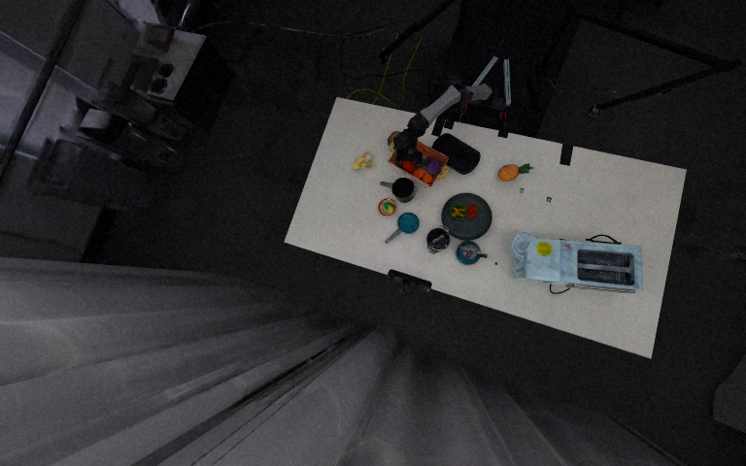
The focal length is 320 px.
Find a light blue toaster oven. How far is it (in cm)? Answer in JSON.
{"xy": [549, 254], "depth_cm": 133.8}
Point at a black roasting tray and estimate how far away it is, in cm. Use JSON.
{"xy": [444, 144], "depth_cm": 171.9}
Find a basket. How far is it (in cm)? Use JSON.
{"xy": [427, 151], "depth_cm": 166.4}
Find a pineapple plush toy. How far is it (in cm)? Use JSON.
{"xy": [506, 173], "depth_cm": 156.9}
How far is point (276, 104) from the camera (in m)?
2.837
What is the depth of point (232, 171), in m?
2.775
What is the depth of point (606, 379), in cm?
205.6
